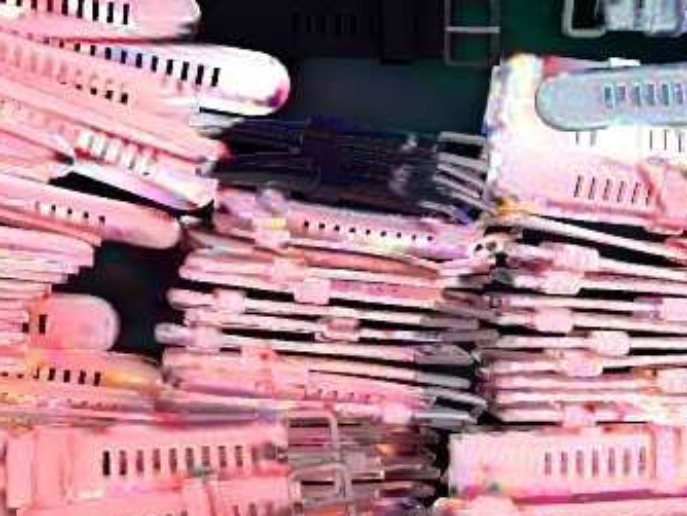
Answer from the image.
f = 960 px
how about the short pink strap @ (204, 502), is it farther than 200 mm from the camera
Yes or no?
yes
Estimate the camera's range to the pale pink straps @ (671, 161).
about 320 mm
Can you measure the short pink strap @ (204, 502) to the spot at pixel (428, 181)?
about 117 mm
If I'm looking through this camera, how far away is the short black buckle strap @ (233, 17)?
about 309 mm
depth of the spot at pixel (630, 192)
about 321 mm
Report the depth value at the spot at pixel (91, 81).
about 293 mm
